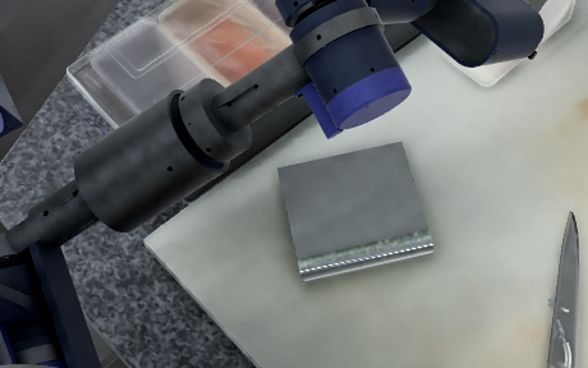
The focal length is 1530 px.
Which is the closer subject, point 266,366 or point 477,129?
point 266,366

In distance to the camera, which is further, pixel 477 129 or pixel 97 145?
pixel 477 129

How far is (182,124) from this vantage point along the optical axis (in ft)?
3.638

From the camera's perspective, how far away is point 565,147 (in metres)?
1.374

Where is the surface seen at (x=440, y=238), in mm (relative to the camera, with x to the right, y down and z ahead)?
(128, 47, 1336)

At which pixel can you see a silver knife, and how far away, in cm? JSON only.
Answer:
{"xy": [566, 294], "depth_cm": 128.7}

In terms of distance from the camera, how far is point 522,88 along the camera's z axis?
4.640ft

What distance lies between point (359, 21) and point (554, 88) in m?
0.408

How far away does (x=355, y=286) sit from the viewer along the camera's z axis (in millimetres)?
1318

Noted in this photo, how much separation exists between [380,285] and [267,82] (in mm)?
293

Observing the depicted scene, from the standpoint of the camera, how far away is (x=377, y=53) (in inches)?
41.45

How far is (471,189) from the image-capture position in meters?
1.360

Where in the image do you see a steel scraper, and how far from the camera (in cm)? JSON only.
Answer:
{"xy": [376, 222], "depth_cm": 133.1}

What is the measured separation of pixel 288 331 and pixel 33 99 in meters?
0.615

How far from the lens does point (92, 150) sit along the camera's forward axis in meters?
1.145

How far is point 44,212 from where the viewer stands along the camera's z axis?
1174 millimetres

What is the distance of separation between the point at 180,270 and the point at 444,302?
0.764 feet

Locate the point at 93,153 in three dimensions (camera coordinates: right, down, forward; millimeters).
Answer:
(-149, -22, 1140)
